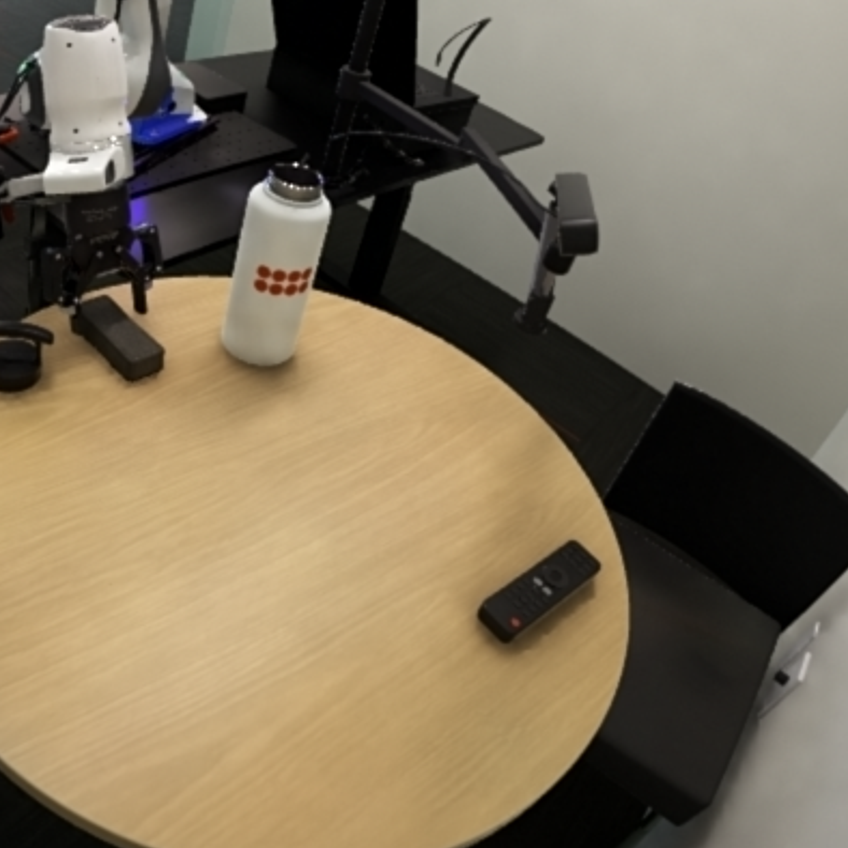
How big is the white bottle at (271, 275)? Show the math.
True span: about 23.7 cm
Opposite edges: (250, 363), (299, 165)
Apparent span = sqrt((299 - 250)^2 + (363 - 165)^2) = 204 px
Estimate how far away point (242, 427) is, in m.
0.905
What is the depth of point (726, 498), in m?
1.229
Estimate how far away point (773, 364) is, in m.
2.166
